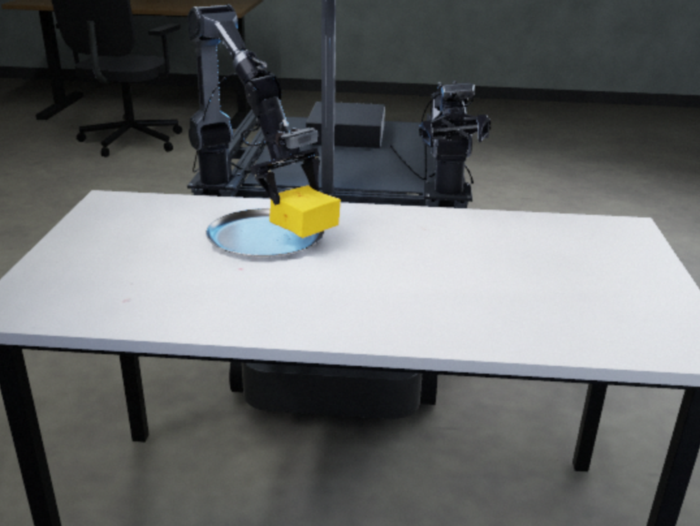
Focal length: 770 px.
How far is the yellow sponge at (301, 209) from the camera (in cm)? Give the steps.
True size ~ 13.4 cm
Edge pixels: (280, 200), (336, 225)
Size in pixels = sqrt((336 - 280)**2 + (225 - 200)**2) = 61 px
Depth = focal length * true size / size in pixels = 770 * 13.4 / 61 = 169.1 cm
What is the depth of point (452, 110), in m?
1.762
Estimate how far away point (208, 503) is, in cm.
205.6
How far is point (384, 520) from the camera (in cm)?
201.7
